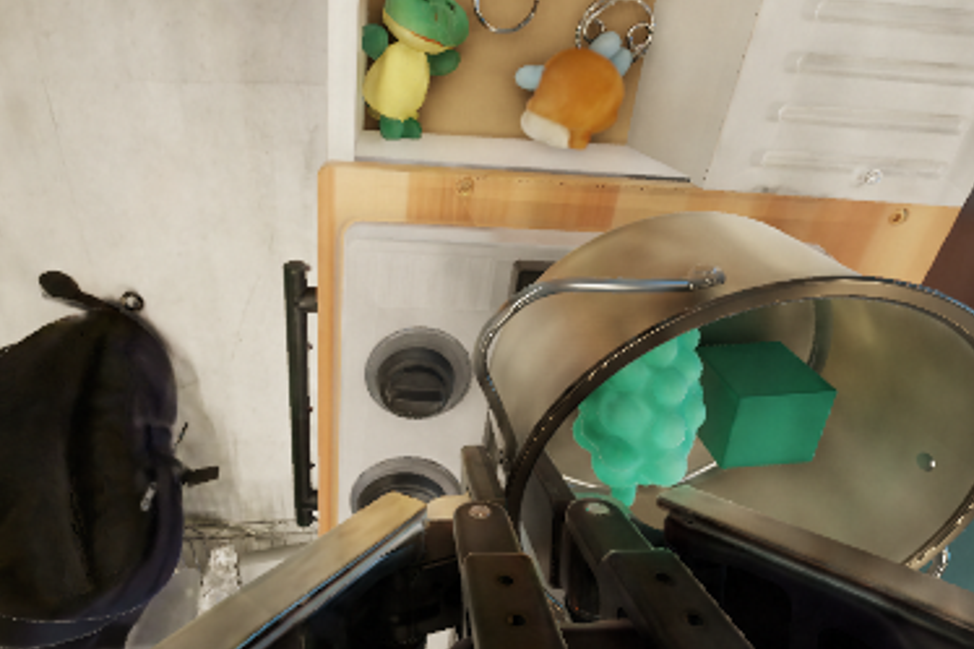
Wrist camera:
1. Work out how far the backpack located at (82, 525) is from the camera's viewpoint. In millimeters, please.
I'd estimate 726 mm.
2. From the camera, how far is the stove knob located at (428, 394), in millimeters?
It's roughly 249 mm from the lens.
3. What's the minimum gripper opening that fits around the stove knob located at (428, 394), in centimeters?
Roughly 3.6 cm.
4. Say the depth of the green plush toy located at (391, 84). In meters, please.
Maybe 0.271 m.
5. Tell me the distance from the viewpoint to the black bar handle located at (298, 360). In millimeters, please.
It's 343 mm away.
